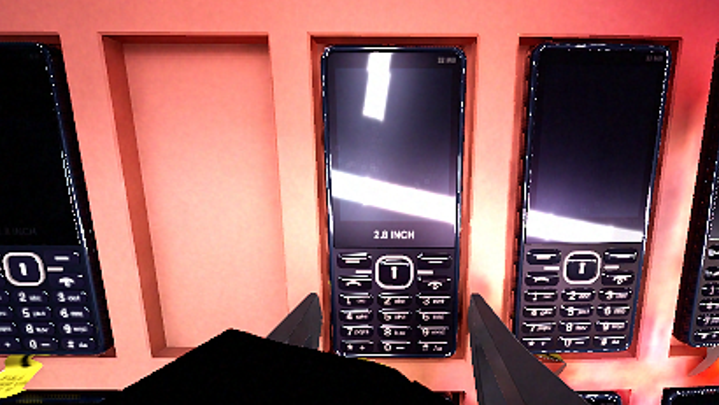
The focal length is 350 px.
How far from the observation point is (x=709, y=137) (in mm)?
126

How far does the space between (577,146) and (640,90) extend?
0.031 metres

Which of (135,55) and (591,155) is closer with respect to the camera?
(591,155)

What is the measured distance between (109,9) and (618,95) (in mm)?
190

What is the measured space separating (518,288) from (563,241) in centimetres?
2.7

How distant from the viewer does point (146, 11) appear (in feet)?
0.475

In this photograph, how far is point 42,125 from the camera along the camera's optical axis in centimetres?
15.6

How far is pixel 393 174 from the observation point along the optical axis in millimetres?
138

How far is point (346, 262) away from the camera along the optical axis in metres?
0.145

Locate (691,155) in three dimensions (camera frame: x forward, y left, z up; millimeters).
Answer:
(123, -134, 19)

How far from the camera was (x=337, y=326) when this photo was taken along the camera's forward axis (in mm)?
150

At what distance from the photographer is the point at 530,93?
0.416 feet

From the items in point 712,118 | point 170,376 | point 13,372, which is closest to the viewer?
point 170,376

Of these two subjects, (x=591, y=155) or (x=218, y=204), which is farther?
(x=218, y=204)

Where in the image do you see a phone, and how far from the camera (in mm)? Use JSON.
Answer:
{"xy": [411, 107], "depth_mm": 133}

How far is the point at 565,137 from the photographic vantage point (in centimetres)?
12.7

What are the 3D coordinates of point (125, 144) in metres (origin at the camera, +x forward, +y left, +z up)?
(0.158, 0.090, 0.022)

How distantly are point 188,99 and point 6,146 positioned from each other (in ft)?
0.228
